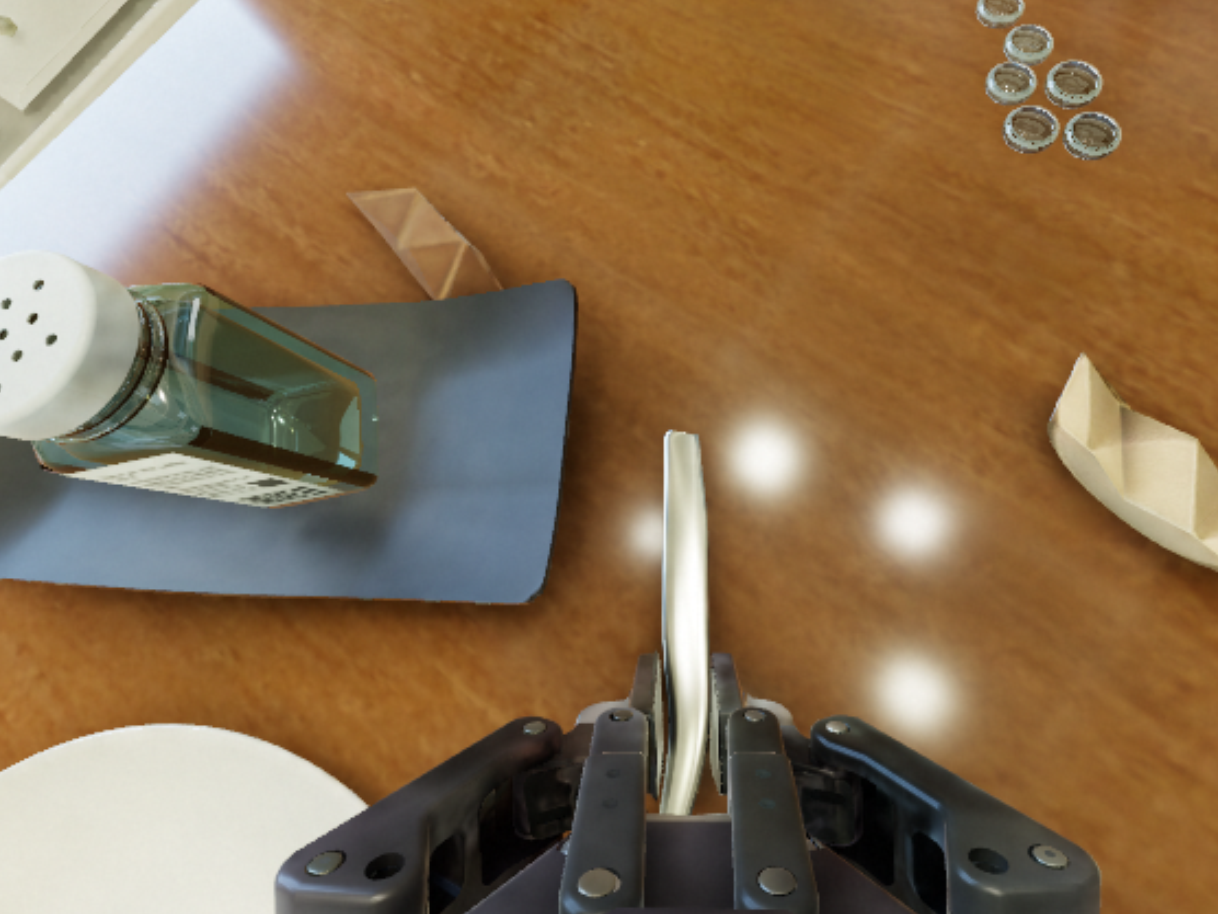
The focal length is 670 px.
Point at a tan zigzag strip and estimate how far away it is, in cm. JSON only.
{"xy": [1124, 470], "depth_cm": 19.8}
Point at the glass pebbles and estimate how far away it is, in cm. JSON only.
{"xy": [991, 7], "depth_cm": 26.1}
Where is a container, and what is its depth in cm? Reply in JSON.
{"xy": [211, 413], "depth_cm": 16.0}
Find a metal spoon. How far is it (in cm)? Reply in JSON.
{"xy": [688, 676], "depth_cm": 19.3}
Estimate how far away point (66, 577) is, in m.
0.223
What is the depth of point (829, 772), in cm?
14.3
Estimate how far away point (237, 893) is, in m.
0.192
